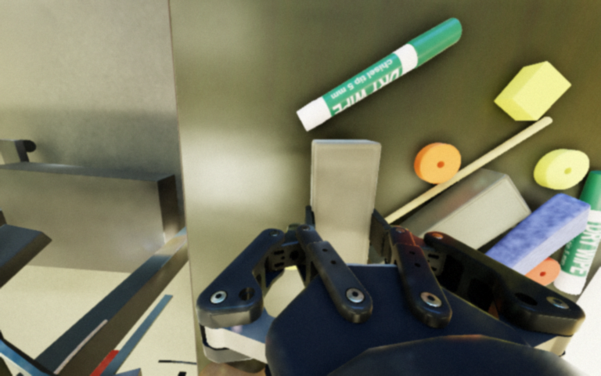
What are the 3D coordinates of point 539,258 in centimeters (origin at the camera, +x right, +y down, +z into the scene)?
(21.1, 6.2, 17.9)

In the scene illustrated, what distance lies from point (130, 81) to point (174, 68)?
95.1 cm

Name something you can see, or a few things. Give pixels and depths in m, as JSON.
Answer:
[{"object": "orange disc", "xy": [448, 159], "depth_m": 0.169}, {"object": "yellow block", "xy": [520, 105], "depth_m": 0.151}, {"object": "blue block", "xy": [534, 246], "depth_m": 0.157}, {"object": "yellow disc", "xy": [566, 164], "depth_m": 0.169}]

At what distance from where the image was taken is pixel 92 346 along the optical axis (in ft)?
1.284

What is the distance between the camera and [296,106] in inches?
6.62

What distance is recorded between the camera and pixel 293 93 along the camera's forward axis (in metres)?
0.165

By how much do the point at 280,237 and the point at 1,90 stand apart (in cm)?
148.8

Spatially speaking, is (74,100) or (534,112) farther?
(74,100)

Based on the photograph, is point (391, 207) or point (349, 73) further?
point (391, 207)

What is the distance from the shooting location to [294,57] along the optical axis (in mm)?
157

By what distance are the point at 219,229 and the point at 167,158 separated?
90.3cm

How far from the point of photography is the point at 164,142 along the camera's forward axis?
0.898 m

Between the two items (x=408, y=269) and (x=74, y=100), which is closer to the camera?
(x=408, y=269)

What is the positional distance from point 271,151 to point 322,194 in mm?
64

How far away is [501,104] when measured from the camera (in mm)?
162

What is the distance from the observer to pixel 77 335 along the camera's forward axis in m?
0.390

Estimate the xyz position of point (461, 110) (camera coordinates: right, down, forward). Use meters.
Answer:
(0.133, -0.064, 0.168)

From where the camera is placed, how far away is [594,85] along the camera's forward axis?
0.162 metres
